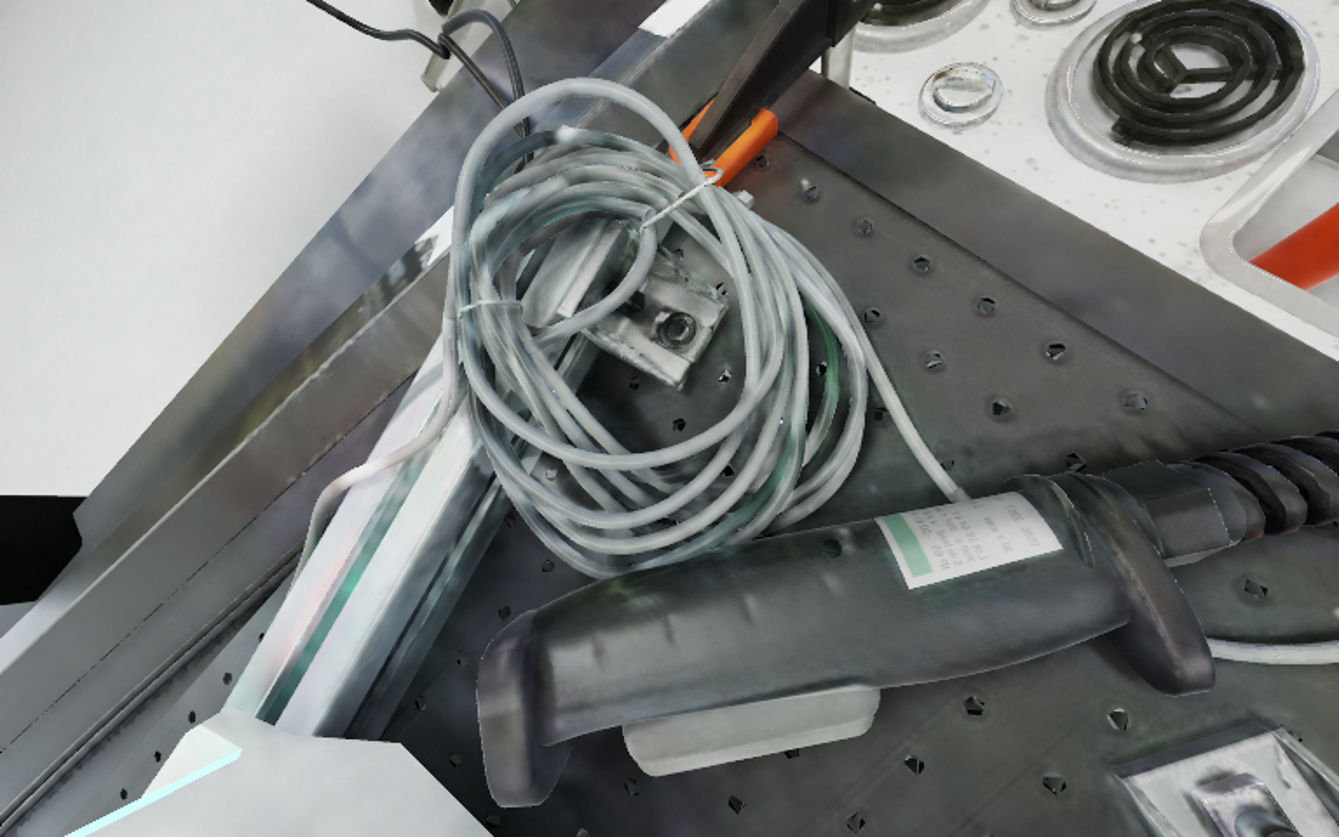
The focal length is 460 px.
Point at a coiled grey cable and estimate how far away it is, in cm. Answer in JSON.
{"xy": [536, 211], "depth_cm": 14.2}
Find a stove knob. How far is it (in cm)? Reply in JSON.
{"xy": [961, 96], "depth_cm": 31.9}
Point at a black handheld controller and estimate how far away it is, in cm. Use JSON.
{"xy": [916, 576], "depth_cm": 11.5}
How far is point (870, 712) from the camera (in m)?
0.12
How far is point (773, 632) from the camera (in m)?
0.12
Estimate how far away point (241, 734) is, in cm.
14.7
